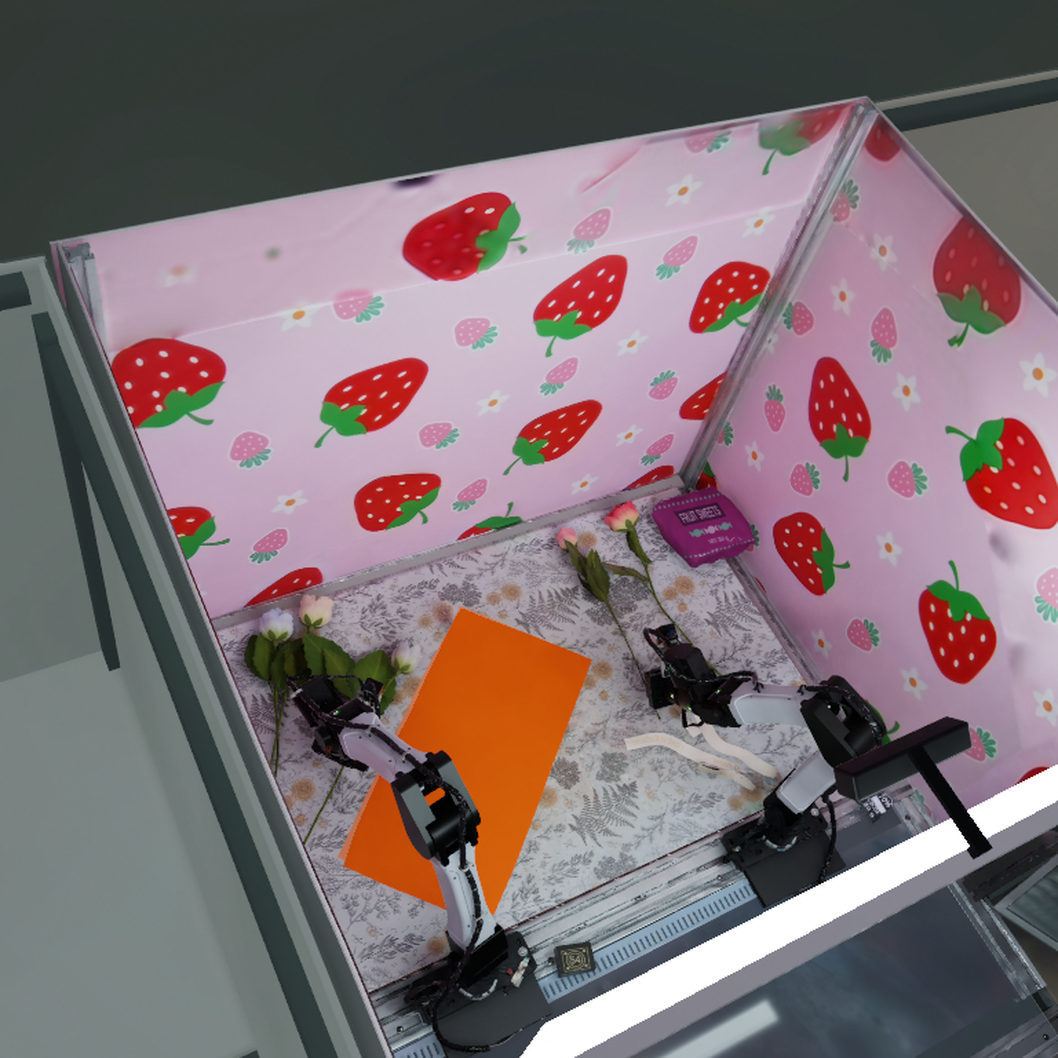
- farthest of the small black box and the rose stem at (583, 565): The rose stem
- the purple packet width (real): 18 centimeters
